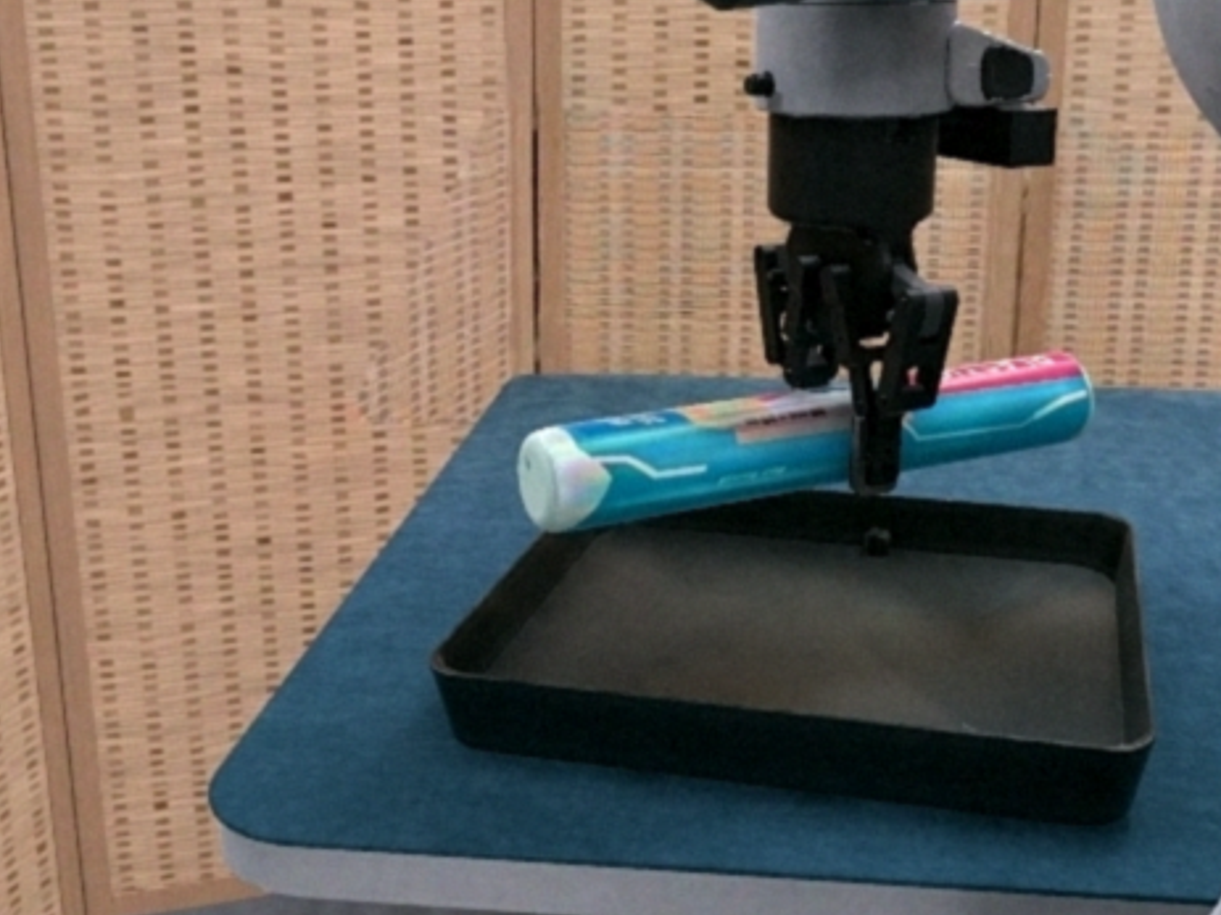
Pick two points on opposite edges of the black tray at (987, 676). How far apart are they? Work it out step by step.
Real size: about 30.9 cm
Edge pixels: (478, 601), (1149, 675)
Apparent size = sqrt((1149 - 478)^2 + (675 - 601)^2) = 675 px
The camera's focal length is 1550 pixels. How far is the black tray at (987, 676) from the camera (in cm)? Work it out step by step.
Depth = focal length * real size / apparent size = 1550 * 30.9 / 675 = 71.0 cm
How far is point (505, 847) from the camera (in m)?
0.59
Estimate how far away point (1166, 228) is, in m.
1.57
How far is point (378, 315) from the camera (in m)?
1.57
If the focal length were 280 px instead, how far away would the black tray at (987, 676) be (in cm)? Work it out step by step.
Depth = focal length * real size / apparent size = 280 * 30.9 / 675 = 12.8 cm
